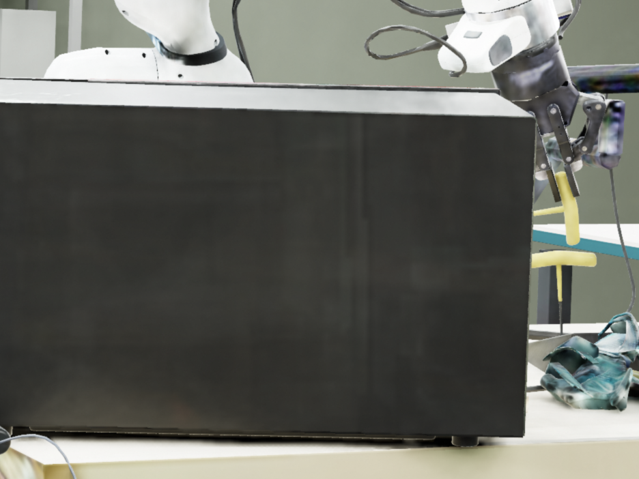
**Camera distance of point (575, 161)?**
2.80 meters

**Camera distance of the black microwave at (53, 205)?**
2.21 meters

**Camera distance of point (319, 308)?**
2.23 meters

